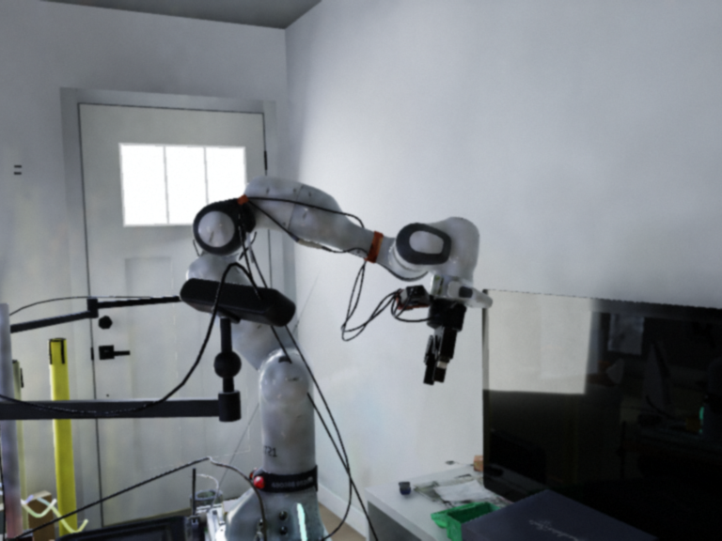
### Is it the case that pixel x=360, y=425 lies farther from the camera than pixel x=211, y=520?
Yes

### Which is the more distant of pixel x=310, y=193 and pixel x=397, y=456?
Pixel x=397, y=456

### Please report the distance between the lens and pixel x=374, y=455. Measure in m.
3.13 m

### I'm wondering how far pixel x=211, y=520 is from pixel x=310, y=193. Measure in m.
0.78 m

### how far away is pixel x=596, y=372 from the camera in this shot
Measure in m.
1.60 m

